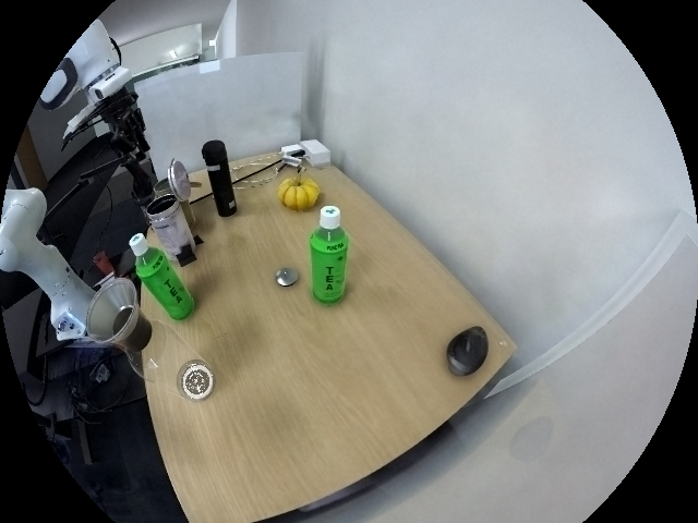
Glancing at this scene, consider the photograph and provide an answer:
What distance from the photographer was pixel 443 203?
63.8 cm

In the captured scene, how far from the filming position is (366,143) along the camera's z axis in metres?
0.84

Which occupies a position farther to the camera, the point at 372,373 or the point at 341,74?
the point at 341,74

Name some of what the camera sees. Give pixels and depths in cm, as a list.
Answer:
- white canister [166,211]: 42.6 cm
- black computer mouse [471,348]: 39.8 cm
- green bottle [329,264]: 40.3 cm
- yellow pumpkin [288,194]: 65.9 cm

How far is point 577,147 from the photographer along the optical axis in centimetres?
26.8

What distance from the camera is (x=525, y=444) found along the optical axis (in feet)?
0.47

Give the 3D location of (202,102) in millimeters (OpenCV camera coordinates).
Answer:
(-588, -636, 696)

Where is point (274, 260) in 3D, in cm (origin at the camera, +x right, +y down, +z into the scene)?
(-17.9, -0.1, 56.1)

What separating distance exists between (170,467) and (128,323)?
0.31 metres

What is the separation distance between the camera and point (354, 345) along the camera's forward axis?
435 mm

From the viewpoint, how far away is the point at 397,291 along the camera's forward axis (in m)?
0.53

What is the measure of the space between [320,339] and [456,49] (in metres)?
0.73

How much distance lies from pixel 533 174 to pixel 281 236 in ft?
2.04

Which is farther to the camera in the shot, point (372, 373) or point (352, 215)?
point (352, 215)

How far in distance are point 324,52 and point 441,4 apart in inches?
26.60

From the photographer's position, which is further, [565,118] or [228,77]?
[228,77]

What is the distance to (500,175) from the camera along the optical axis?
45.3 cm

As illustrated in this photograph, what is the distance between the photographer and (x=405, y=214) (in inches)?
31.55
